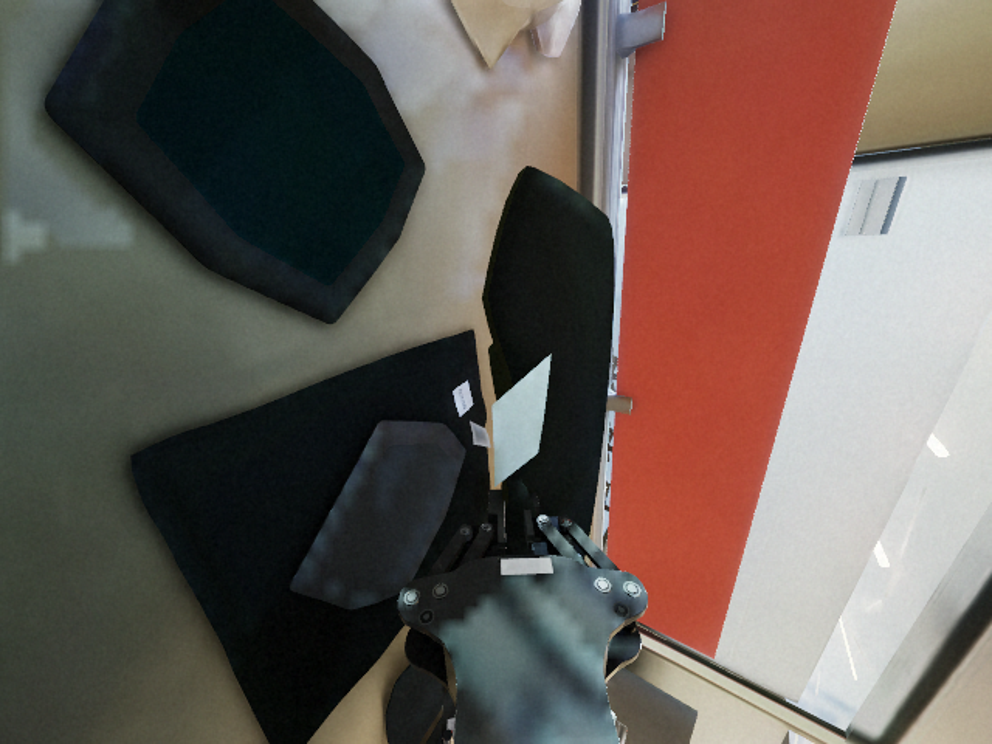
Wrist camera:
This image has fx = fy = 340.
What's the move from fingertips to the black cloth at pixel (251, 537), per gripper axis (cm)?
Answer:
18.0 to the left, then 5.9 down, then 3.2 forward
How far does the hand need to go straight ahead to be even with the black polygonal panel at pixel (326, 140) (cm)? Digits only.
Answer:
12.1
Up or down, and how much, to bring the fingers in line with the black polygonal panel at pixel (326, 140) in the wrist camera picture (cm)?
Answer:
20.5 up
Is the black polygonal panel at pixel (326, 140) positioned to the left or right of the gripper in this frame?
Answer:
left
